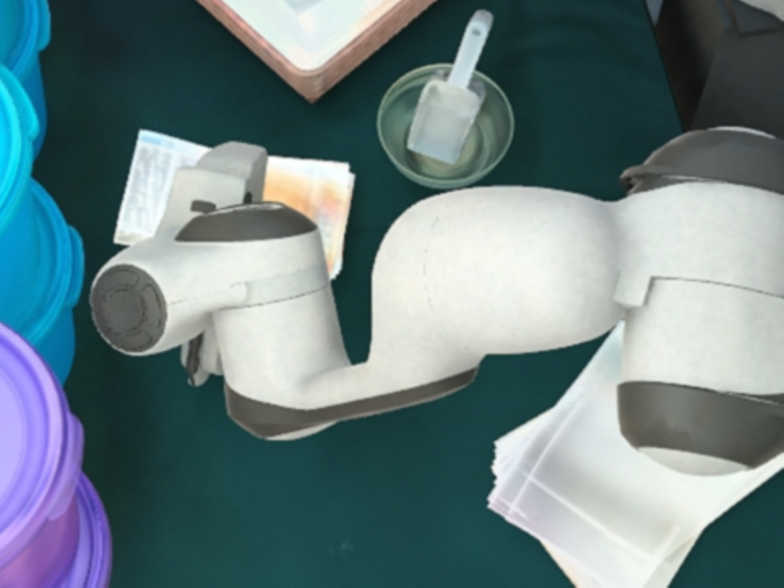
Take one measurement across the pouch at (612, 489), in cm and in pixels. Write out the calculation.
Real size ≈ 14.4 cm
Endpoints: (545, 446), (694, 542)
Size in pixels = √((694 − 545)² + (542 − 446)²) = 177 px
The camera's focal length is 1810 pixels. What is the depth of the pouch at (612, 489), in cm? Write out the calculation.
Depth = focal length × real size ÷ size in pixels = 1810 × 14.4 ÷ 177 = 147.3 cm
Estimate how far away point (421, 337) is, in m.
1.200
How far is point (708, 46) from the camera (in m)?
1.840
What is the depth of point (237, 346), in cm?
138.0
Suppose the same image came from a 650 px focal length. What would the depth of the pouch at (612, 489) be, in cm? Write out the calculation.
Depth = focal length × real size ÷ size in pixels = 650 × 14.4 ÷ 177 = 52.9 cm
